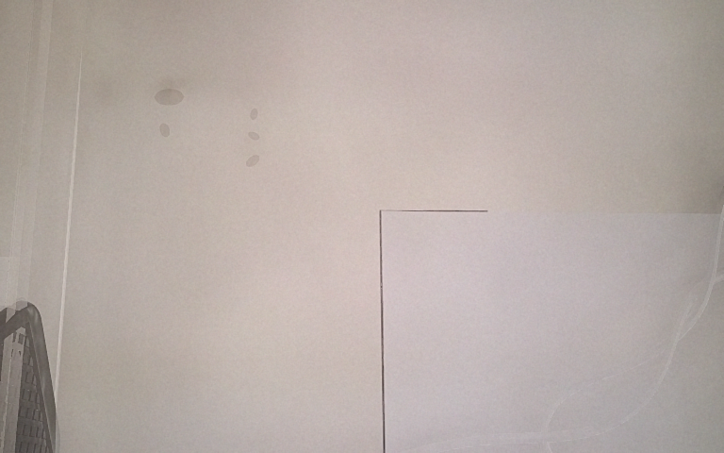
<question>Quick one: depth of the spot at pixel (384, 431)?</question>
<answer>5.9 cm</answer>
